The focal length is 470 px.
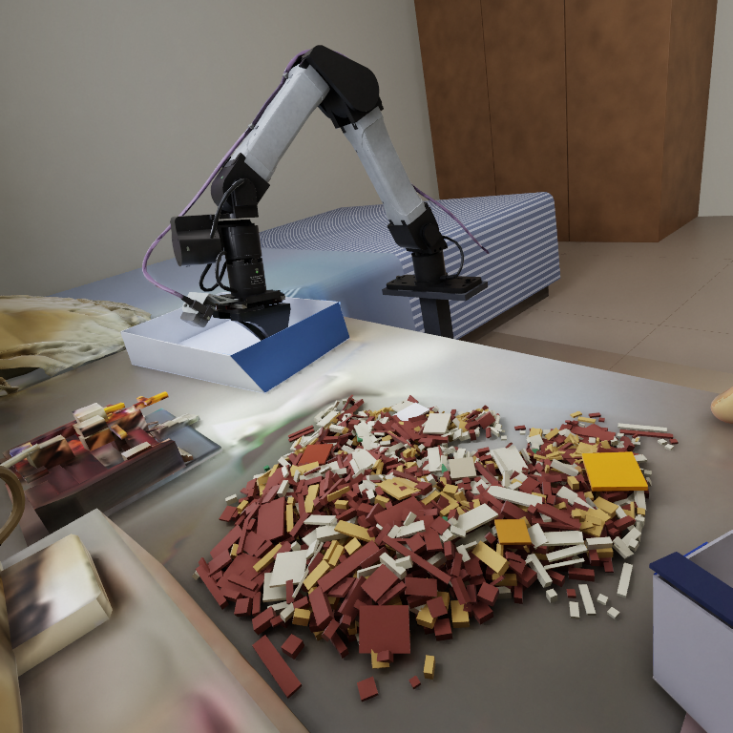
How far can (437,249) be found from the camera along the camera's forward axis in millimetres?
904

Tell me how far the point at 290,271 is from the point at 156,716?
1.435m

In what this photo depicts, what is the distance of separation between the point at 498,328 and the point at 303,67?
141.4 cm

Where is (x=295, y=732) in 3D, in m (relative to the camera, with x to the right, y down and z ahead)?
(-0.033, 0.172, 0.223)

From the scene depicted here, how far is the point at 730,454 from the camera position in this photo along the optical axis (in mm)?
395

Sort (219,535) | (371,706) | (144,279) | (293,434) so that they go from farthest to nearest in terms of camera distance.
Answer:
(144,279) > (293,434) > (219,535) > (371,706)

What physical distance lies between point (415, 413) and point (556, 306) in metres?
1.704

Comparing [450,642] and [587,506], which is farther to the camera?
[587,506]

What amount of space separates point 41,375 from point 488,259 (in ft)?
4.688

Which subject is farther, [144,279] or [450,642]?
[144,279]

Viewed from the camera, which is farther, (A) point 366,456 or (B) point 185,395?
(B) point 185,395

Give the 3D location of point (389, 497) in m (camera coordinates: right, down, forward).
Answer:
(0.020, 0.110, 0.396)

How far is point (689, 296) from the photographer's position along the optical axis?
1.846 meters

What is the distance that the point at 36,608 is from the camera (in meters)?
0.256

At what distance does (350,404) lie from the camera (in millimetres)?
603

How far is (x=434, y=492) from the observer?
14.89 inches

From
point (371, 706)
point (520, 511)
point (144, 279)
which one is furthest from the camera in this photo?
point (144, 279)

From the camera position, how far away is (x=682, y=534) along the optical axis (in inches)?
13.18

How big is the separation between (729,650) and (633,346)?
1.562 m

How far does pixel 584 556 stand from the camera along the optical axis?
328mm

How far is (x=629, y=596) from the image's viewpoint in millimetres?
302

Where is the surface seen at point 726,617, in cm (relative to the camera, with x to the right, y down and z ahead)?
(15.7, 10.9, 20.6)

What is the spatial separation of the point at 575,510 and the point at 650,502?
73 mm
